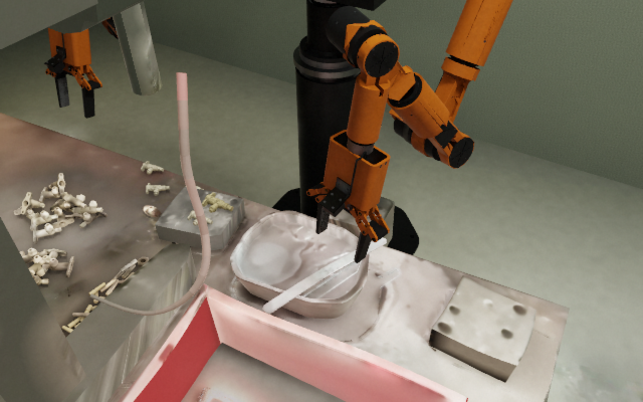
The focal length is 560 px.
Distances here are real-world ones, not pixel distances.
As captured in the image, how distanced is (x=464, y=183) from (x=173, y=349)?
1.939m

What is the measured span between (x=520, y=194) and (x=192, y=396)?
1.948m

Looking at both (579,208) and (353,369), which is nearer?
(353,369)

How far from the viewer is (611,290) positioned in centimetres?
203.2

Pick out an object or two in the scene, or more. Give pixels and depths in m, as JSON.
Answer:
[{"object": "yellowish fitting", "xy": [208, 198], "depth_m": 1.130}, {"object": "pipe fitting", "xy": [48, 231], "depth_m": 1.119}, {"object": "block", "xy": [464, 326], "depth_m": 0.911}, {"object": "flat white strip", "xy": [277, 302], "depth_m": 0.922}, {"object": "cable", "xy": [203, 227], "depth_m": 0.803}]

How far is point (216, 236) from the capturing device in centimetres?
107.4

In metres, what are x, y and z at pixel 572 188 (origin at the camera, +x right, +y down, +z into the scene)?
(1.108, -0.055, 2.454)

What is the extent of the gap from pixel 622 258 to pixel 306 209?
4.554 feet

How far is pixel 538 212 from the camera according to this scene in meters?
2.340

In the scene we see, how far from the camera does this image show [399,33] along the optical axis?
2.596 m

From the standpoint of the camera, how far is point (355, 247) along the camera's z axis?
1032 millimetres

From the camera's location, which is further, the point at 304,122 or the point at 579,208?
the point at 579,208

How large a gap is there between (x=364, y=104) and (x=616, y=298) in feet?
5.662

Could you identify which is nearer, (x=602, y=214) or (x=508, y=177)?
(x=602, y=214)

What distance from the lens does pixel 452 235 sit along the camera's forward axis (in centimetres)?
224.1

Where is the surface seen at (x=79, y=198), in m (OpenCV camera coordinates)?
(-0.500, -0.005, 1.149)

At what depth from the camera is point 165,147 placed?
2683 mm

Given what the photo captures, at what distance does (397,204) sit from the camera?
93.64 inches
